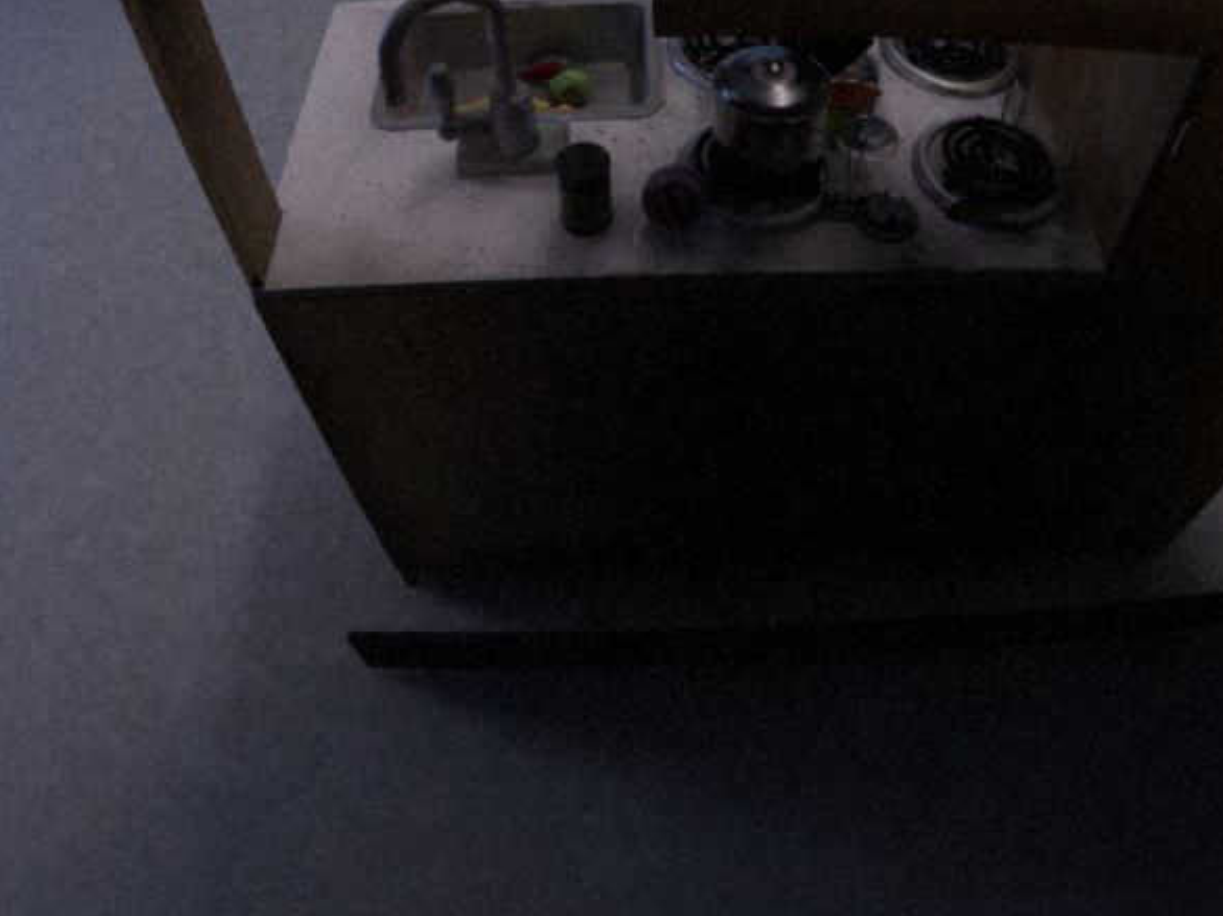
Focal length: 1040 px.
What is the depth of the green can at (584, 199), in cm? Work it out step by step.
Actual size ≈ 7.4 cm
Endpoints: (580, 142), (587, 236)
Size in pixels = √((587 - 580)² + (236 - 142)²) = 94 px
Distance = focal length × actual size / size in pixels = 1040 × 7.4 / 94 = 81.9 cm
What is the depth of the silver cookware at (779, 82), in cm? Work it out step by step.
Actual size ≈ 8.8 cm
Endpoints: (715, 82), (829, 82)
Size in pixels = 829 - 715 = 114 px
Distance = focal length × actual size / size in pixels = 1040 × 8.8 / 114 = 80.3 cm
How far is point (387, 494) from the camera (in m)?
1.058
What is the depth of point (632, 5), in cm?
96.5
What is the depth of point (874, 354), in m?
0.864
